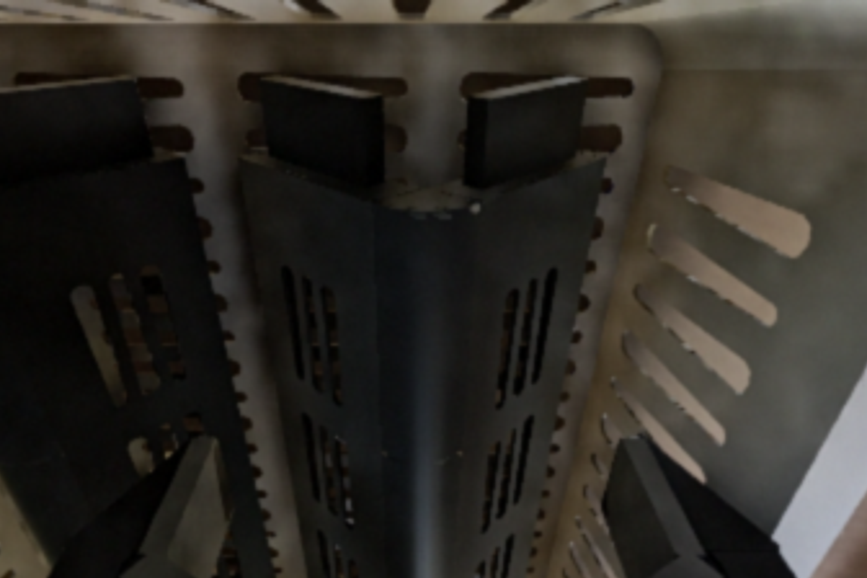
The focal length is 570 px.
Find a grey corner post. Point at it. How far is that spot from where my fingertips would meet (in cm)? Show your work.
Where the fingertips would meet: at (416, 417), depth ≈ 17.4 cm
Grey corner post: at (339, 202), depth ≈ 12.0 cm
Forward = object depth - fingertip depth = 12.0 - 17.4 = -5.4 cm
Right of the fingertips ≈ -1.7 cm
Down from the fingertips ≈ -5.0 cm
Straight-line distance = √(forward² + right² + down²) = √((-5.4)² + (-1.7)² + (-5.0)²) = 7.6 cm
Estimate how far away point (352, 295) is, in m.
0.131
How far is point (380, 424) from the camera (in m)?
0.146
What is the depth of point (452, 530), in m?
0.168
